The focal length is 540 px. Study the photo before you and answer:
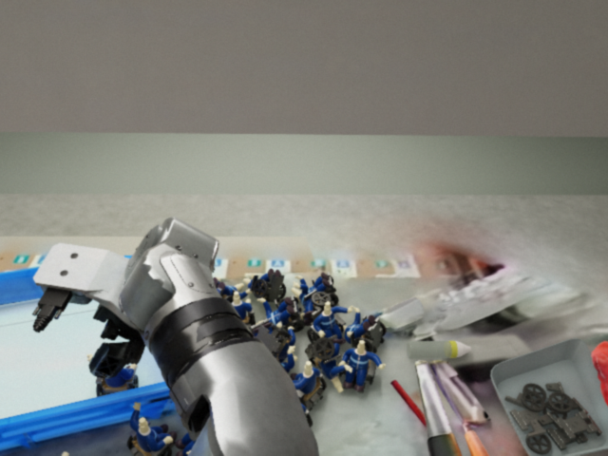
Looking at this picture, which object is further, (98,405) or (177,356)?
(98,405)

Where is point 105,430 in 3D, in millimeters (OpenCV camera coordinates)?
(-214, 219, 581)

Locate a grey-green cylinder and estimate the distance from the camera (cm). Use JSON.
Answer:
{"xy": [415, 350], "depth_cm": 66.1}

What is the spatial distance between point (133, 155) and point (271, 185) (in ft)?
0.947

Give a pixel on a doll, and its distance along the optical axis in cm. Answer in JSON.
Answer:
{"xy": [357, 330], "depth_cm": 67.2}

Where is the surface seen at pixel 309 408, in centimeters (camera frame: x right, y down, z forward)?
(0.6, 20.2, 60.3)

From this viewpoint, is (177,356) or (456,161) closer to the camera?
(177,356)

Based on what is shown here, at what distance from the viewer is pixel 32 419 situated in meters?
0.525

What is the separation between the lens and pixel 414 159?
107.0cm

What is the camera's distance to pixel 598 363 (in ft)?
2.087

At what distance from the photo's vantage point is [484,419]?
0.598 meters

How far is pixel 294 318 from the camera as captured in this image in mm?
695

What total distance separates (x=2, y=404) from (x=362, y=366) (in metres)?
0.406

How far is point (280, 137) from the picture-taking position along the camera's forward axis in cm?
112.4

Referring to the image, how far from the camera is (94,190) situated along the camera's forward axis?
947mm

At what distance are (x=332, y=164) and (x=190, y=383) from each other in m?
0.769

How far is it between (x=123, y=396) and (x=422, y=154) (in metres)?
0.754

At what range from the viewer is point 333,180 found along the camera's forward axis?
0.999 meters

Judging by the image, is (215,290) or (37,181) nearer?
(215,290)
